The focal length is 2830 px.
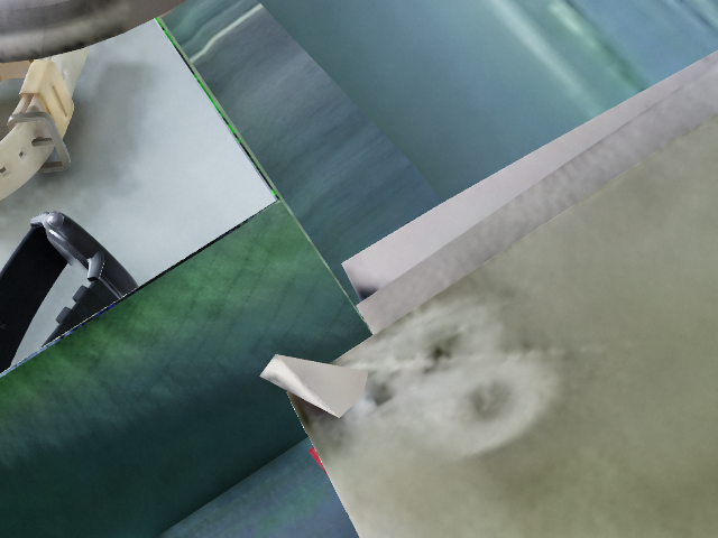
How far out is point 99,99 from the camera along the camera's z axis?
2.887 feet

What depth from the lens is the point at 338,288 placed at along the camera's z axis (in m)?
0.718

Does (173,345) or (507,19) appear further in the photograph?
(507,19)

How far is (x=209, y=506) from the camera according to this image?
2.434 ft

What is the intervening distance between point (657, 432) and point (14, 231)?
370mm

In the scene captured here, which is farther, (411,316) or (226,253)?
(226,253)

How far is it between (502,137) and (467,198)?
20.2 centimetres

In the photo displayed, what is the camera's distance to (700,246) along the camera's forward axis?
54.9cm

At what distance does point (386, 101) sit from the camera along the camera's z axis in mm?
831

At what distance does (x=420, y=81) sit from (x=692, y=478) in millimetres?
337

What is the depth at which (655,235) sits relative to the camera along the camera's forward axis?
55.6 centimetres

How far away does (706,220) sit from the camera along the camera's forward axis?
0.553 m

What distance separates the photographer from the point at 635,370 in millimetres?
534

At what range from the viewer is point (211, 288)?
2.304 feet

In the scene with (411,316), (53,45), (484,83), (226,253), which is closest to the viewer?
(53,45)

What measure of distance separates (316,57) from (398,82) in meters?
0.036

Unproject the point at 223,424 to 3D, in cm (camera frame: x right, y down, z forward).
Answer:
(-3.5, 4.0, 72.9)

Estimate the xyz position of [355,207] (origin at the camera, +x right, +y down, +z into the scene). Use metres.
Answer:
(-0.001, -0.017, 0.795)

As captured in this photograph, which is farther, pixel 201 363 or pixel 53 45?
pixel 201 363

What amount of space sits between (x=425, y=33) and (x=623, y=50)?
0.232ft

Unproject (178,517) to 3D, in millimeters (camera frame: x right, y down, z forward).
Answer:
(-47, 65, 740)

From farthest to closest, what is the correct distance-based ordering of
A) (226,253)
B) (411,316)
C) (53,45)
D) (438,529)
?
(226,253) → (411,316) → (438,529) → (53,45)
